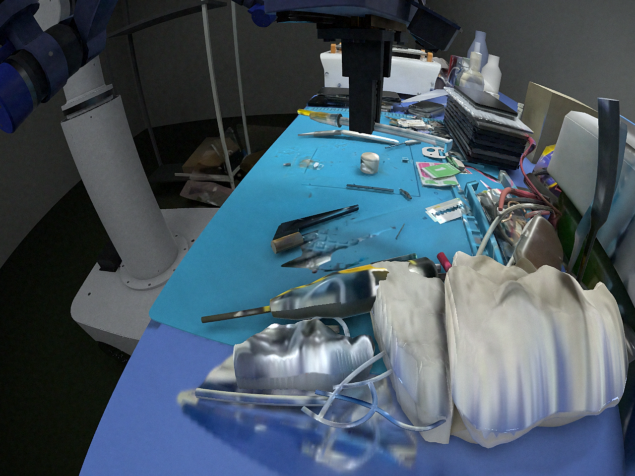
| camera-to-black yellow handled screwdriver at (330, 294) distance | 131 mm |
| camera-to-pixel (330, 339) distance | 118 mm |
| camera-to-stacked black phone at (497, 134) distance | 250 mm |
